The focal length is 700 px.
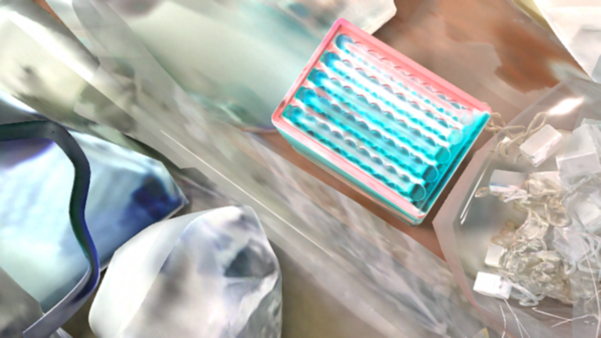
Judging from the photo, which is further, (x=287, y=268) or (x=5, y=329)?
(x=287, y=268)

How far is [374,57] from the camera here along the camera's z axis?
0.503 metres

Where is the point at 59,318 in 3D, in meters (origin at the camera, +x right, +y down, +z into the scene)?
(-0.154, 0.096, 0.445)

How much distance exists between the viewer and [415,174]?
486mm

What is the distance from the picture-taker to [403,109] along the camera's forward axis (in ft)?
1.625

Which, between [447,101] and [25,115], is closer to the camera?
[447,101]

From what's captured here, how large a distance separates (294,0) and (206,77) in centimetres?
10.2

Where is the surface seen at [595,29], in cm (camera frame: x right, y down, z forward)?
(21.1, -10.0, 49.7)

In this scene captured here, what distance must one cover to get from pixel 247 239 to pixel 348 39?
17.7 centimetres

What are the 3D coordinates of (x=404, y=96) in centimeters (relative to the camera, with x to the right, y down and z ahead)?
(7.4, -5.2, 49.7)

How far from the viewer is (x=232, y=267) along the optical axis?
541 mm

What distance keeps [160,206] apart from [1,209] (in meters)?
0.134

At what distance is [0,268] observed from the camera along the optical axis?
47.6 cm

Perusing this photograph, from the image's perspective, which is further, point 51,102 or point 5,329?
point 51,102

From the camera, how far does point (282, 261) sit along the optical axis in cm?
58.1

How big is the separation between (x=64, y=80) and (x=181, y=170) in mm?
138

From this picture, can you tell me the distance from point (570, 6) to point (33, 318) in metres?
0.419

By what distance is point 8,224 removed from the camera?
0.583 metres

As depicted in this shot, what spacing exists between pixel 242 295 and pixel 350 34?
21.2 cm

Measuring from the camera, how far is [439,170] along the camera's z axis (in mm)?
484

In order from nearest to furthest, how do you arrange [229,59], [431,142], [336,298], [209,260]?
[431,142] → [209,260] → [336,298] → [229,59]

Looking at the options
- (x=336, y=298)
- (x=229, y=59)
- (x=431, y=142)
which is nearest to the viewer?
(x=431, y=142)

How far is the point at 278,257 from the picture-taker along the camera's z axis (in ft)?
1.910
